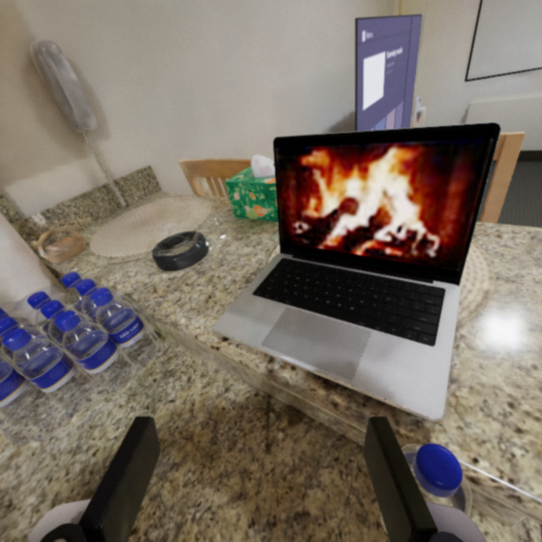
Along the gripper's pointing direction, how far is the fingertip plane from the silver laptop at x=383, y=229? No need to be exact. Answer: About 33 centimeters, forward only.
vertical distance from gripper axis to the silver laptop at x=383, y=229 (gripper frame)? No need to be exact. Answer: Moving 2 centimeters up aligns it.
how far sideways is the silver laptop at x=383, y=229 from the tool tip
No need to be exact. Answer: 18 centimeters right.
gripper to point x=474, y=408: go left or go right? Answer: From what I can see, right.
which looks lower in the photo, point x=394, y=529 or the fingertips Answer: In the photo, point x=394, y=529 appears lower than the fingertips.
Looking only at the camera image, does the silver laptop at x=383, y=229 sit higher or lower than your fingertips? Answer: The silver laptop at x=383, y=229 is higher in the camera image.
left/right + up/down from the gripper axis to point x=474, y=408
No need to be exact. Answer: Shift 22 centimeters right and 13 centimeters down.
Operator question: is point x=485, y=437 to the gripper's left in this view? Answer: no
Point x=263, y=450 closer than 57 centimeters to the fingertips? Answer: yes
